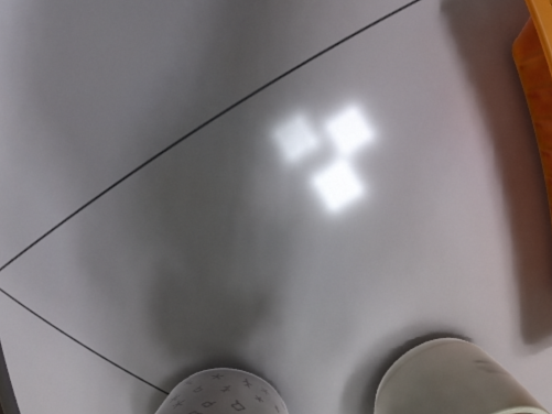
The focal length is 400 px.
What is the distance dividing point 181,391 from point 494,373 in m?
0.15

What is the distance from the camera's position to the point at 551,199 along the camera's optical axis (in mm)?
188

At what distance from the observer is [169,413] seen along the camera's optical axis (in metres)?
0.16

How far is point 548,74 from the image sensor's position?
14.9 centimetres

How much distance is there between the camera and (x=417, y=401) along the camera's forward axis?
0.512 feet

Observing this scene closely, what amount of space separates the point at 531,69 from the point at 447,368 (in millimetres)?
148

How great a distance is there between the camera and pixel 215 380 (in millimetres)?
183

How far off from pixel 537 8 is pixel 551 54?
0.060 ft

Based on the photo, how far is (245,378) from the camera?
19.1cm

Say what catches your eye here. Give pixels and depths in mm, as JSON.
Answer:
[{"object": "white mug", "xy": [468, 379], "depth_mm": 150}]

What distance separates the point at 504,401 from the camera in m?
0.13

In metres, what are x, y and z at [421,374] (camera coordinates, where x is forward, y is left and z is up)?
(0.170, -0.071, -0.078)

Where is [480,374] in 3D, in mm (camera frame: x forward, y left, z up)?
(151, -93, -72)

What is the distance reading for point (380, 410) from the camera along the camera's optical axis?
0.18m

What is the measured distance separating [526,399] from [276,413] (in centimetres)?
11.3
